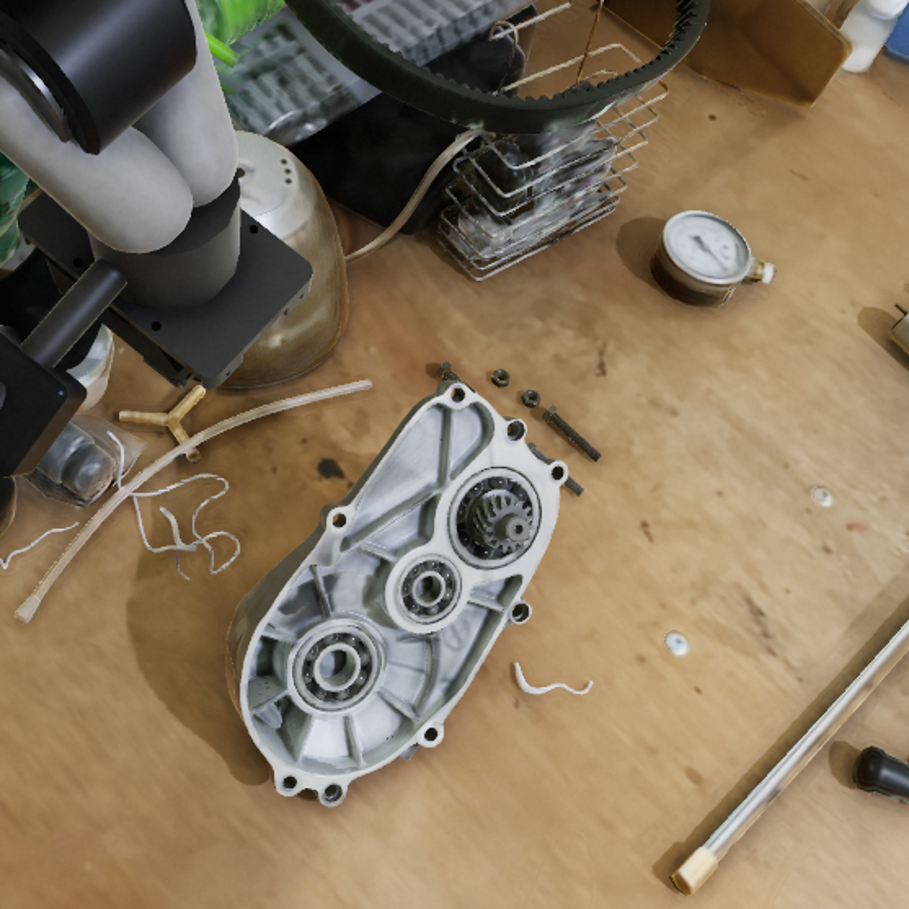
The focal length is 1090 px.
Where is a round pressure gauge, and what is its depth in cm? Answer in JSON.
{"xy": [697, 273], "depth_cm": 67.8}
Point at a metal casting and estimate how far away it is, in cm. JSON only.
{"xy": [423, 519], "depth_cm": 49.7}
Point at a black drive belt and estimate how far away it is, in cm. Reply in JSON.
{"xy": [516, 115], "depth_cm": 58.7}
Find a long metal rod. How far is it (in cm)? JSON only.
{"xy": [779, 779], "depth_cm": 53.2}
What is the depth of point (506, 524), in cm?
47.8
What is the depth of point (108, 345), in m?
0.574
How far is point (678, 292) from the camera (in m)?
0.696
